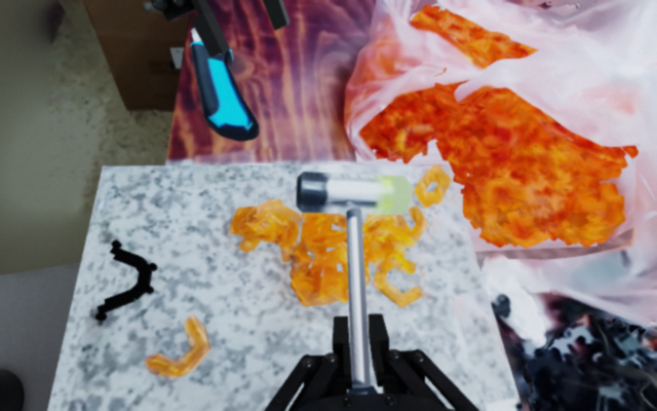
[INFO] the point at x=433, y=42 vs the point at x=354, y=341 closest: the point at x=354, y=341
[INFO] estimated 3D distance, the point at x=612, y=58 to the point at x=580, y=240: 15.7 centimetres
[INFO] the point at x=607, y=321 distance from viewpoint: 28.9 centimetres
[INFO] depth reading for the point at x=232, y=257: 25.4 centimetres
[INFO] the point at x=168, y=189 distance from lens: 26.8 centimetres
